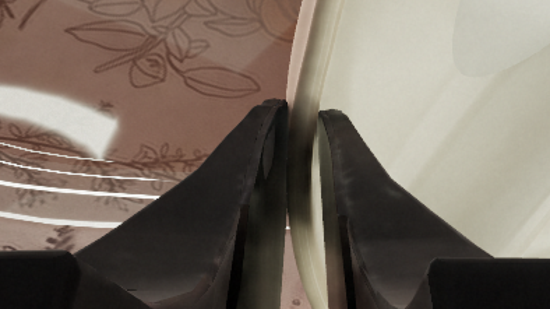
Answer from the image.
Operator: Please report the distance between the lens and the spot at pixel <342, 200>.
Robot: Approximately 9.9 cm.
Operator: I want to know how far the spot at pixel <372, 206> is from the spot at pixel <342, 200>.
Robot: Approximately 0.4 cm.
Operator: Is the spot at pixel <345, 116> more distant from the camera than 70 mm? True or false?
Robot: True.
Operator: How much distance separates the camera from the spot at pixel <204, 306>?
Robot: Approximately 6.9 cm.
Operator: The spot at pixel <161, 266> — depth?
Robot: Approximately 7.6 cm.
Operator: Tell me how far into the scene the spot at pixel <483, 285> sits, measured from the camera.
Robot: Approximately 3.4 cm.
